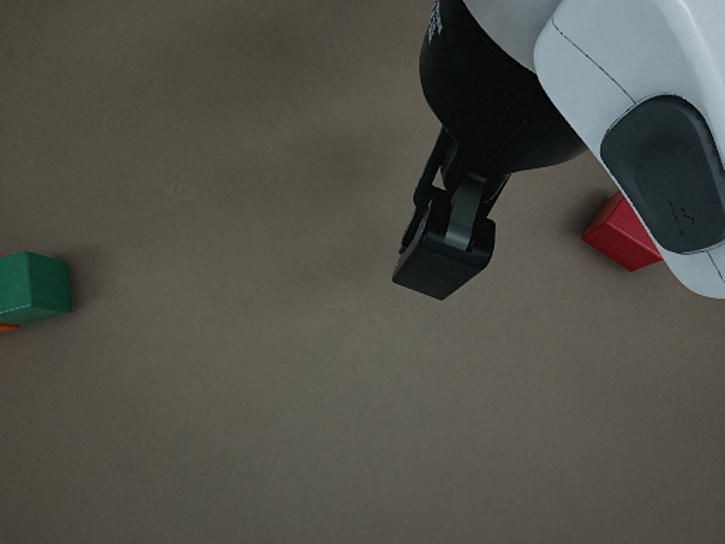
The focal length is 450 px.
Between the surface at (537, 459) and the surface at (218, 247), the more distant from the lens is the surface at (218, 247).
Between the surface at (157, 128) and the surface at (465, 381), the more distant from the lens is the surface at (157, 128).
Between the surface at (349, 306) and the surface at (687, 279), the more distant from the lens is the surface at (349, 306).
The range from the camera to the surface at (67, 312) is 41.3 cm.
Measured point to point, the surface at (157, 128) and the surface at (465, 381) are 37.9 cm apart.
